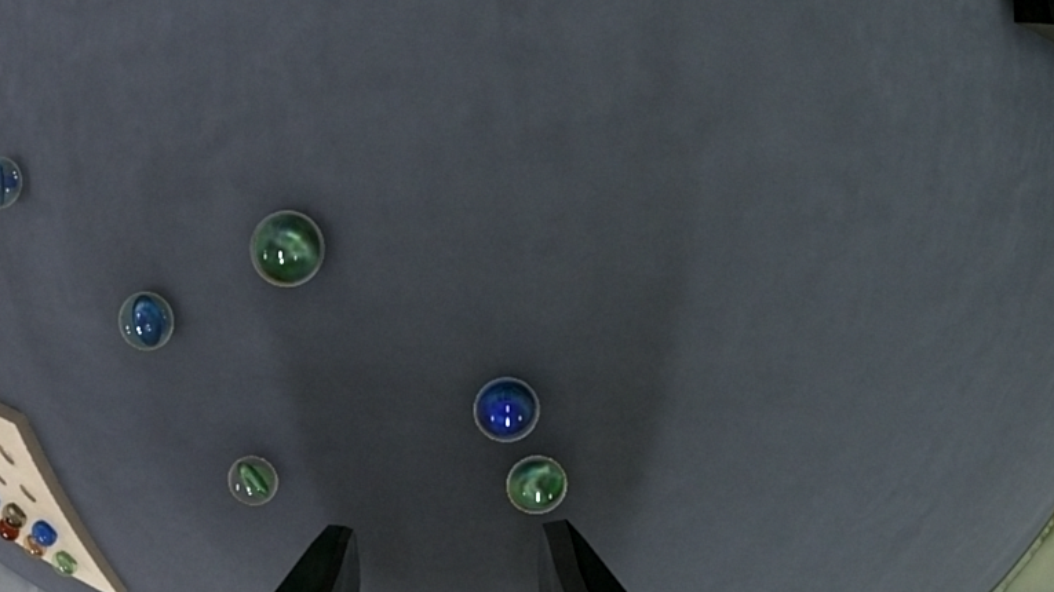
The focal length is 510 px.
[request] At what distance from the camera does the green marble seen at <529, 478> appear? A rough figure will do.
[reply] 10 centimetres
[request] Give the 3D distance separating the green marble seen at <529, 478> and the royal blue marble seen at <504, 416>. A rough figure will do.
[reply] 2 centimetres
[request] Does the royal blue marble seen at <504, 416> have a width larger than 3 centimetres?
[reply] No
